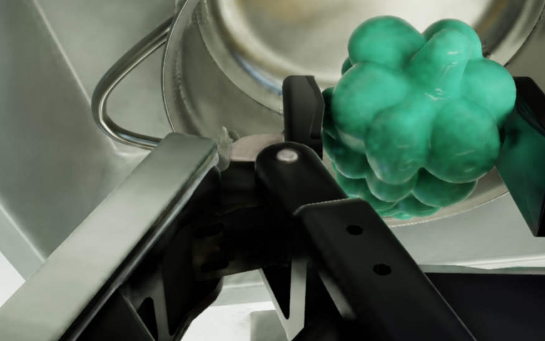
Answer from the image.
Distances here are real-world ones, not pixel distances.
Can you estimate how far the spot at (303, 336) is from the spot at (245, 283)? Answer: approx. 173 millimetres
How do the spot at (303, 336) and the spot at (221, 172) compare, which is closer to the camera? Answer: the spot at (303, 336)
the depth at the spot at (245, 283)? Answer: approx. 262 millimetres
